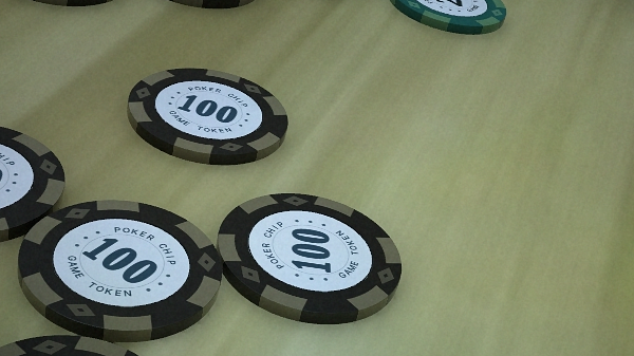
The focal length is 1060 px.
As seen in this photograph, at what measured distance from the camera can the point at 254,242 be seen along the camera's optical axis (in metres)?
0.226

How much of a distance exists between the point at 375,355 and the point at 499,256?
1.96 inches

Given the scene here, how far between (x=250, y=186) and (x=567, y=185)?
3.38 inches

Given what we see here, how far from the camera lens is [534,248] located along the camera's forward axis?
0.251 meters

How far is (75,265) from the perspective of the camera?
0.685ft

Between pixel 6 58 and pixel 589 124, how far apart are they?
0.533ft

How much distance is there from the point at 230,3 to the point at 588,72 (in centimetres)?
11.4

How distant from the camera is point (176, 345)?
0.201 meters

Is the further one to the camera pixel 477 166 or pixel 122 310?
pixel 477 166

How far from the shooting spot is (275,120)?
268 millimetres

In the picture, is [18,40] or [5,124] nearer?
[5,124]

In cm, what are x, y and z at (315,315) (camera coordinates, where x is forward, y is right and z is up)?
(21.2, 0.0, -2.7)

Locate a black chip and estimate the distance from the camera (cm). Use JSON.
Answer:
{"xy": [197, 129], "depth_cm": 25.7}

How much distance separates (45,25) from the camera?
291mm

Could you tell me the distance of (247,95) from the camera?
0.276 metres

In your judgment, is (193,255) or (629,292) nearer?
(193,255)

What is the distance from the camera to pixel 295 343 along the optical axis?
20.8cm

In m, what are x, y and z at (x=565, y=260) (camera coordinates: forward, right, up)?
(0.249, 0.058, -0.019)
